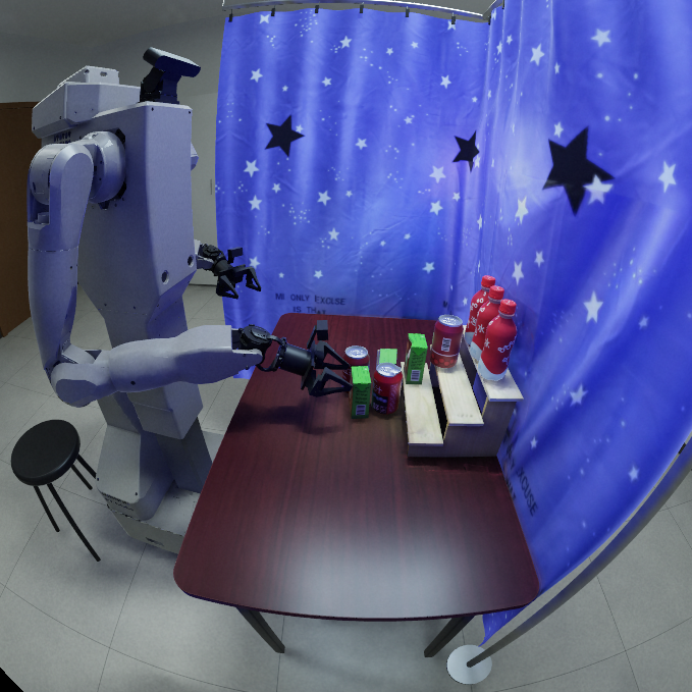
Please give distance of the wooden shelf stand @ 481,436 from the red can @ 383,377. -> approx. 9.7 in
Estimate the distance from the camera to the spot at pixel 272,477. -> approx. 26.5 in
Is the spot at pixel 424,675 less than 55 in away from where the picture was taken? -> yes
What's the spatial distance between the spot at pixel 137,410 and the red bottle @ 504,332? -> approx. 39.7 in
